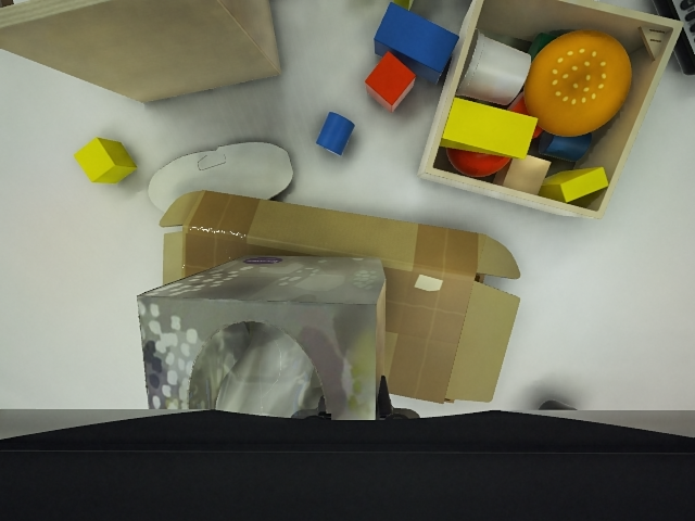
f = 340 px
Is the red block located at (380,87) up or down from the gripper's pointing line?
up
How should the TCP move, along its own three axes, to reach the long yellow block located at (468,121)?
0.082 m right; 0.160 m up; 0.083 m forward
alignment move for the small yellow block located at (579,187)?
0.162 m right; 0.113 m up
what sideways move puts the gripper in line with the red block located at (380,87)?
0.023 m right
